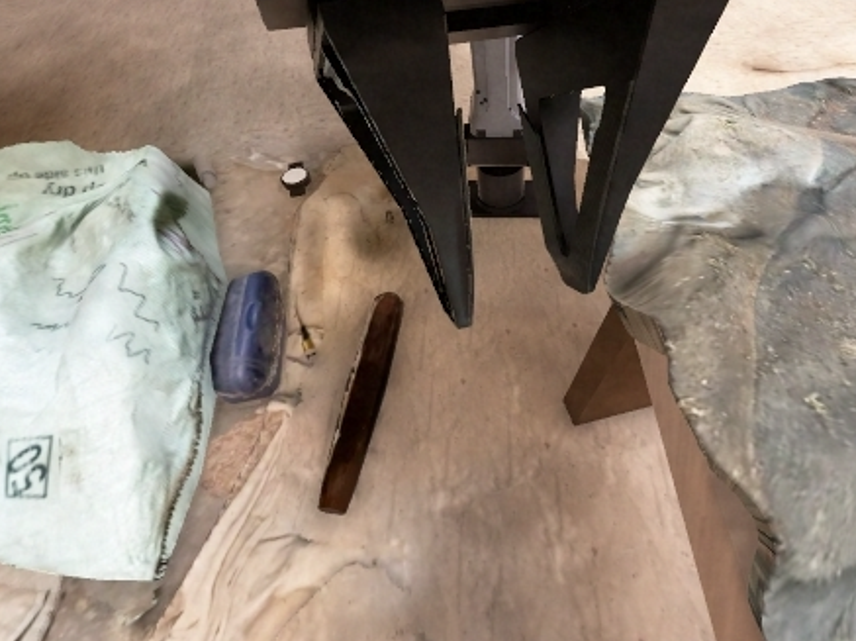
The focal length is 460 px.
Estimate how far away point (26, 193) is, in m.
0.567
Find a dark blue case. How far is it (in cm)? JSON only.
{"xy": [249, 326], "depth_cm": 49.2}
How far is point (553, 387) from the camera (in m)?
0.461
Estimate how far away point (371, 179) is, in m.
0.680
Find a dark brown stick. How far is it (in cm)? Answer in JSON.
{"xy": [357, 400], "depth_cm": 42.9}
